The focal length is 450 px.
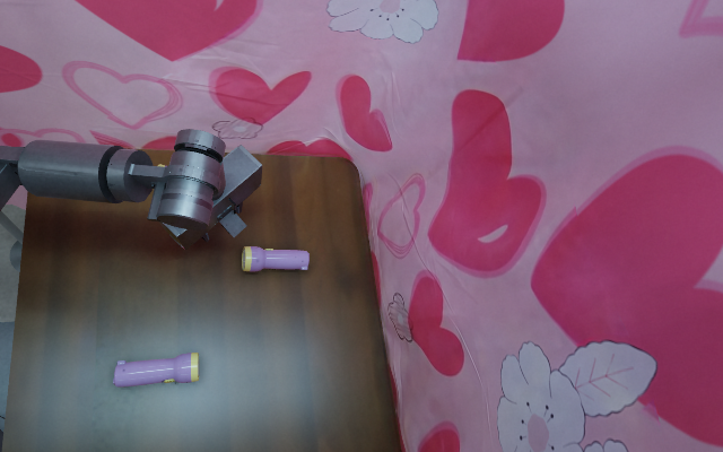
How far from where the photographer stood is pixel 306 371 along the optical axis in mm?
791

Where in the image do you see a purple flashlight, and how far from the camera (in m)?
(282, 261), 0.809 m

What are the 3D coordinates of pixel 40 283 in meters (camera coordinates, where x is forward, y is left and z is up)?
(0.702, 0.505, -0.090)

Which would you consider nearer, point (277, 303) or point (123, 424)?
point (123, 424)

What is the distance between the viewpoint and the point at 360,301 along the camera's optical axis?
34.30 inches

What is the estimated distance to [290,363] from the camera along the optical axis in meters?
0.79

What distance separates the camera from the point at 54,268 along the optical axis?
0.71m

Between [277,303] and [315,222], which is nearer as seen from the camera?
[277,303]

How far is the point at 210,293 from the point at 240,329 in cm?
8.2

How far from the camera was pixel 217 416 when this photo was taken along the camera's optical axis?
720 millimetres

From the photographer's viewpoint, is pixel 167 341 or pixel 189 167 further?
pixel 167 341

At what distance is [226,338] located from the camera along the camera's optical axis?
0.77 m

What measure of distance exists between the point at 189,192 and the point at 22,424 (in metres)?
0.48

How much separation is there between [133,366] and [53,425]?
13.0 centimetres

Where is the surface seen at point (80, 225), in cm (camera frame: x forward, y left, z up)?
(75.0, 47.2, 0.1)

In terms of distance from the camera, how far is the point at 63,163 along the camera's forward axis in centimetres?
45.3

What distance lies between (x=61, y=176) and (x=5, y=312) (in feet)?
3.74

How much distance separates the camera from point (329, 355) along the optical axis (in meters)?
0.81
